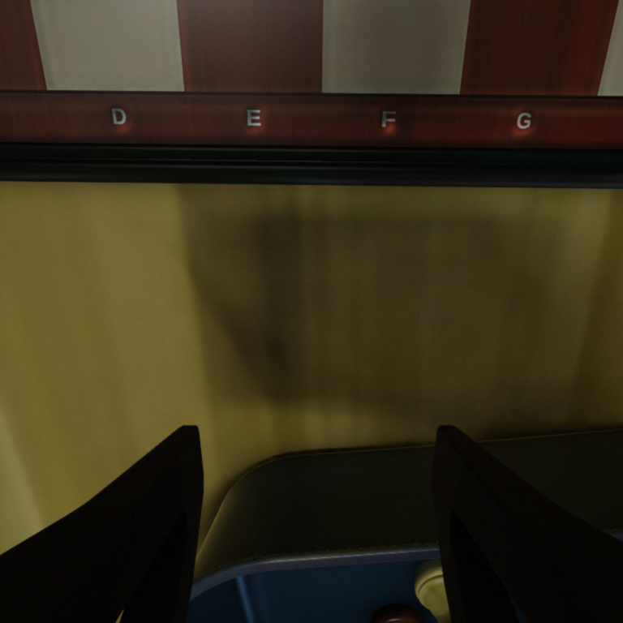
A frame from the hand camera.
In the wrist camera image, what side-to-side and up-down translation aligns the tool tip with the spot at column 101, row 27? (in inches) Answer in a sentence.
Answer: To point right at the spot at column 101, row 27, I need to shift 2.1 in left and 2.6 in up.
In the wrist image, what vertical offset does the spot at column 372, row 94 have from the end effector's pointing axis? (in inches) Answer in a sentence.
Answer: The vertical component of the spot at column 372, row 94's offset from the gripper axis, in the wrist image, is 2.0 in up.
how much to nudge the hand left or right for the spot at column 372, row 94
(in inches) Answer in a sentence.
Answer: In the left-right direction, the spot at column 372, row 94 is displaced from the claw by 0.6 in right.
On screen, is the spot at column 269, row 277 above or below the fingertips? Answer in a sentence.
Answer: The spot at column 269, row 277 appears above the fingertips in the 2D image.
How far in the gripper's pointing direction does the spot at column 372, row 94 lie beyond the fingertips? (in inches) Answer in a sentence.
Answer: Along where the gripper points, the separation between its tips and the spot at column 372, row 94 is 3.1 in.
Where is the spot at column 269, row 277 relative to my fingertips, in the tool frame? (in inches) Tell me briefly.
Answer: Move 0.6 in left, 0.5 in down and 4.1 in forward.
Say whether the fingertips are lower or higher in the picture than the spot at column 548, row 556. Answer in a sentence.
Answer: In the picture, the fingertips appear higher than the spot at column 548, row 556.
